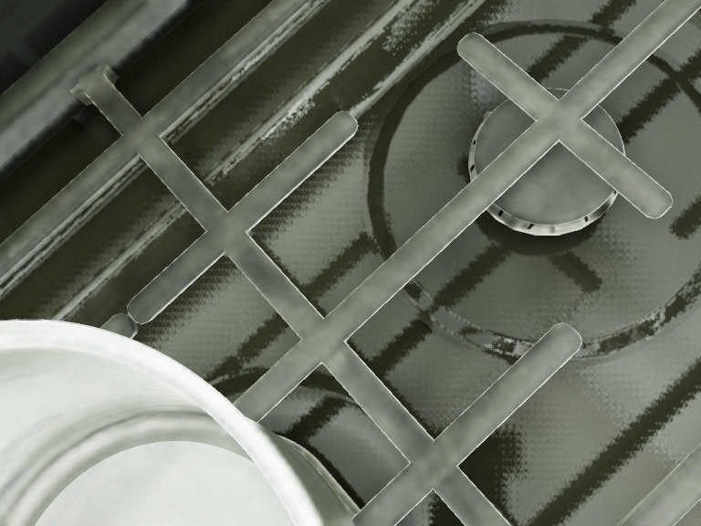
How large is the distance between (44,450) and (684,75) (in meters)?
0.278

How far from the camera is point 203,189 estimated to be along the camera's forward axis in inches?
9.54

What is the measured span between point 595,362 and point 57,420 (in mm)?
190

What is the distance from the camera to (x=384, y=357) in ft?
0.921

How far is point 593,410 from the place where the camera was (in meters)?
0.264

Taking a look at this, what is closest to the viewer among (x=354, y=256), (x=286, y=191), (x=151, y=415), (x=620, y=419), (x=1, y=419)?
(x=1, y=419)

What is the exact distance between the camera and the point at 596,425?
0.263 m

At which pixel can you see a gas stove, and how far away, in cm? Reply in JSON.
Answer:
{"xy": [85, 66], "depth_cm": 26.3}

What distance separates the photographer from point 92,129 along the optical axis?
11.53 inches

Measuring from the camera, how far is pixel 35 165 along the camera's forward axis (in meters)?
0.293

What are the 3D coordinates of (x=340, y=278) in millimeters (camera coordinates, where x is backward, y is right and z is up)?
(-292, -4, -6)

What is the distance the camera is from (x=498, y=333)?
0.892ft

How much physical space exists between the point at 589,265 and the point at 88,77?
202mm

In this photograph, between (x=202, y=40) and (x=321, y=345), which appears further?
(x=202, y=40)

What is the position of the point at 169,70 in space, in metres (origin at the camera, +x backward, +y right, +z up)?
(-0.294, -0.076, 0.080)

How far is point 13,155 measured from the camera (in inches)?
10.38

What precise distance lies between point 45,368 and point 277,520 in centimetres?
7.9

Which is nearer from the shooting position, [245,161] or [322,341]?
[322,341]
